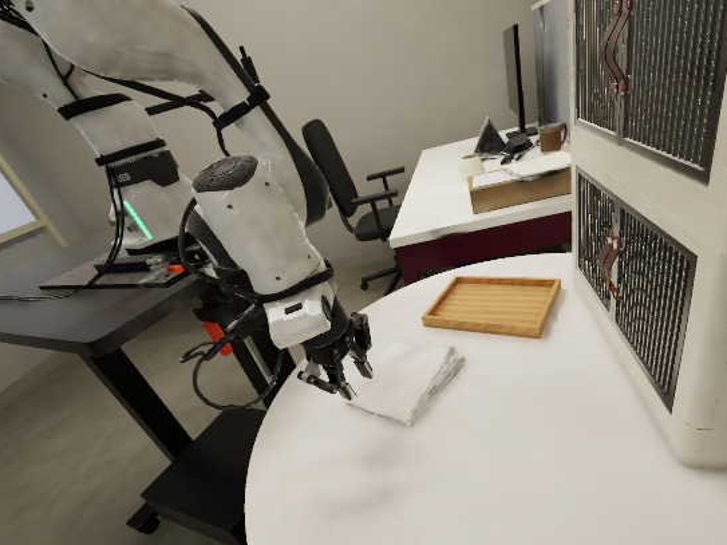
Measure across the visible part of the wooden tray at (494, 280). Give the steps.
Actual size ≈ 22.0 cm
Edge pixels: (458, 279), (555, 282)
Size in the image = √((555 - 458)² + (282 - 279)²) = 97 px
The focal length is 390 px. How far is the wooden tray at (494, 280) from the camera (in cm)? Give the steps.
Distance from the camera = focal length × actual size / size in the image = 390 × 22.0 / 97 = 88.5 cm
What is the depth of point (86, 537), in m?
1.541
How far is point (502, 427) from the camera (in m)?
0.559
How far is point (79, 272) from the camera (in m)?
0.862
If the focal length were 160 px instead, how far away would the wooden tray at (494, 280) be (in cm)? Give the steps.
Distance from the camera = focal length × actual size / size in the image = 160 × 22.0 / 97 = 36.3 cm
